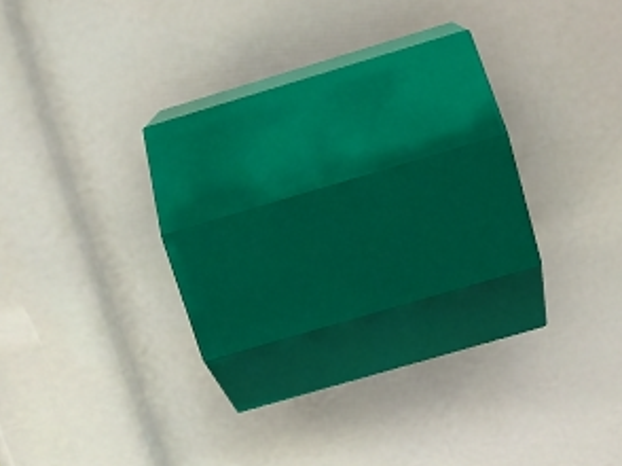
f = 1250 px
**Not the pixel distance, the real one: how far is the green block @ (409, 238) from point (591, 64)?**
2.0 inches

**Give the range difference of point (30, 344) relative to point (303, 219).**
1.7 inches

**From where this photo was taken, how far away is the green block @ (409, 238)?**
5.5 inches

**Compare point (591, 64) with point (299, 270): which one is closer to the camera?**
point (299, 270)

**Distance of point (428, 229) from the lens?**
5.4 inches

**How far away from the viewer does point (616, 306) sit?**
7.1 inches

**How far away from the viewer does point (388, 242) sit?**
5.5 inches

